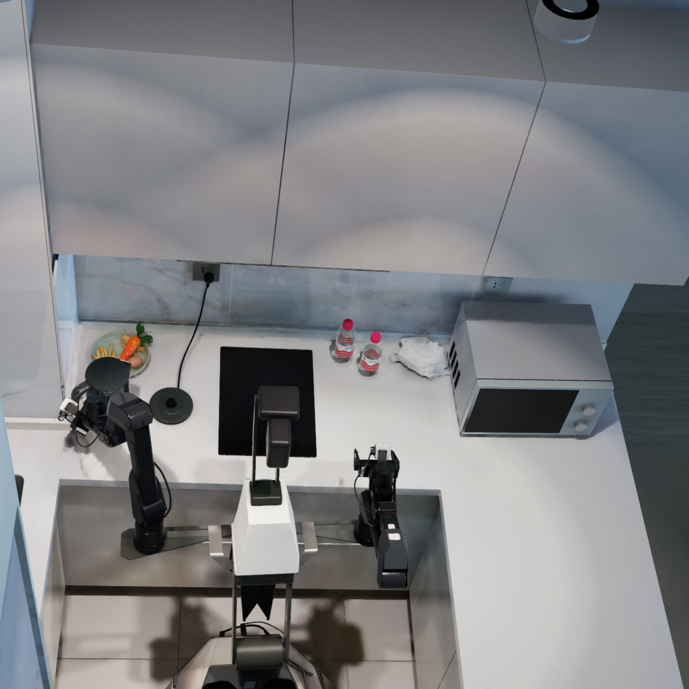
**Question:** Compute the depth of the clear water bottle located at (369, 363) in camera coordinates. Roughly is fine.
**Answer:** 13 feet

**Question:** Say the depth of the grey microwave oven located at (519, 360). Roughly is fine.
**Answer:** 12 feet

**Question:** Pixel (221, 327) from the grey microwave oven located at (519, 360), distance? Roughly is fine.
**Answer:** 3 feet

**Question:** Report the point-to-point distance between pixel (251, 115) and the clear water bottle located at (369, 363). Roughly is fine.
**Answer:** 4 feet

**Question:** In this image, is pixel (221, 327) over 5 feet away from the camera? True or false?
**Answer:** true

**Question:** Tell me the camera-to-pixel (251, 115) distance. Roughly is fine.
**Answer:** 9 feet

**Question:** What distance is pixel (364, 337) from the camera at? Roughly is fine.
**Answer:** 13 feet

